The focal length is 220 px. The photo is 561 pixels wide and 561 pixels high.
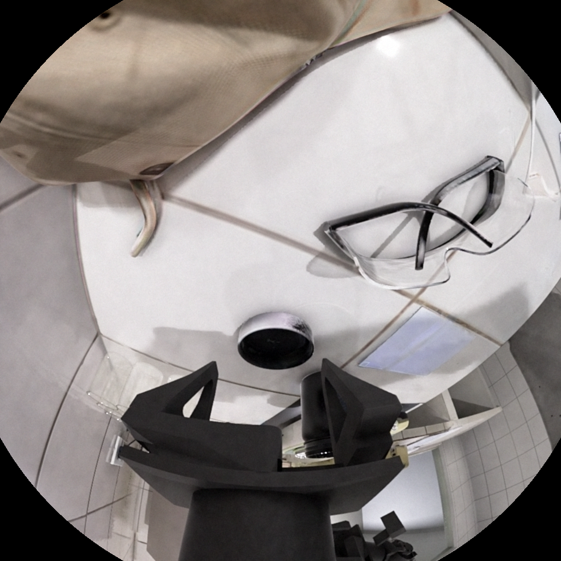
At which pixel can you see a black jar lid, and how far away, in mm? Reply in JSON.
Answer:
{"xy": [275, 329], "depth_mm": 183}

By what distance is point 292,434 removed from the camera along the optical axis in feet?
1.058

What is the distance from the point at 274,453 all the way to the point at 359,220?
11.7cm

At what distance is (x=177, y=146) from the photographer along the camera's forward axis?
7.1 cm

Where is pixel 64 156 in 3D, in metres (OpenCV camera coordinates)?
(-0.068, -0.039, 0.038)

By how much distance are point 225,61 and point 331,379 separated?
15.7 centimetres

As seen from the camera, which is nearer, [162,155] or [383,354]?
[162,155]

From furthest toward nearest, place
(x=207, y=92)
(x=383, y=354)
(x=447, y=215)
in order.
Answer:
(x=383, y=354), (x=447, y=215), (x=207, y=92)

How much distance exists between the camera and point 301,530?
0.119ft

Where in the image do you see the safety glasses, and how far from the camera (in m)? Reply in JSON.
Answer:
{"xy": [481, 239], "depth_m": 0.088}

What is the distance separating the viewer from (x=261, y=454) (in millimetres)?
60

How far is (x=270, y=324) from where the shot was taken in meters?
0.162

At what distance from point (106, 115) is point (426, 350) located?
1.008ft

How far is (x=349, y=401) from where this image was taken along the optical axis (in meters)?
0.091

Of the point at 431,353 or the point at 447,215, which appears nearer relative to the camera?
the point at 447,215

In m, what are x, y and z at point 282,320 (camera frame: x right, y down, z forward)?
(0.002, 0.030, 0.166)

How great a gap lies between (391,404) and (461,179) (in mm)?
132

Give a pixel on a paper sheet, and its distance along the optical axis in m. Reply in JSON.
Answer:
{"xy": [431, 339], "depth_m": 0.201}

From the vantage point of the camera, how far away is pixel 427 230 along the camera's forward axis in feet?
0.346

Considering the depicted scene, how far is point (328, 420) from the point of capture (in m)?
0.123
